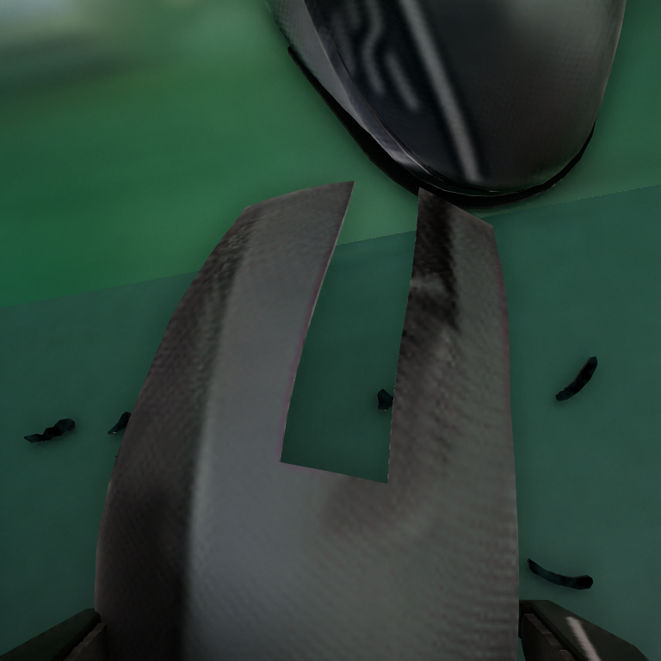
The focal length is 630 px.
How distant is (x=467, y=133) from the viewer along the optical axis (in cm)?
12.5

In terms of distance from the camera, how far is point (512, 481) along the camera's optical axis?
0.275ft

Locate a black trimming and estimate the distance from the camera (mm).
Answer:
(588, 583), 126 mm

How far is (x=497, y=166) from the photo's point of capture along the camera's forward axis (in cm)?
13.0

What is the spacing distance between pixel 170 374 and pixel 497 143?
80 millimetres

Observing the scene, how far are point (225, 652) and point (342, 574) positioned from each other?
18 millimetres

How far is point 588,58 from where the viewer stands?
0.121m

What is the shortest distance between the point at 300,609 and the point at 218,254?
0.056 metres

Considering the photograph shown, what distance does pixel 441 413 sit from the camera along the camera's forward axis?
3.28 inches

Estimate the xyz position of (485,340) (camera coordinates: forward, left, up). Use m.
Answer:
(0.092, -0.023, -0.001)

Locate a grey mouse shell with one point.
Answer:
(201, 449)

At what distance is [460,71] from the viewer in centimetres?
11.8

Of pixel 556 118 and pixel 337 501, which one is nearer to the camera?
pixel 337 501

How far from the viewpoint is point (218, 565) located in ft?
0.261

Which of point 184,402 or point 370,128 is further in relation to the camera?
point 370,128

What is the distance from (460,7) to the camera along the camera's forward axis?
4.47 inches

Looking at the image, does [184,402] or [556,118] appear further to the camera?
[556,118]

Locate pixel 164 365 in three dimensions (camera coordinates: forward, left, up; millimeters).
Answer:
(92, 24, -5)
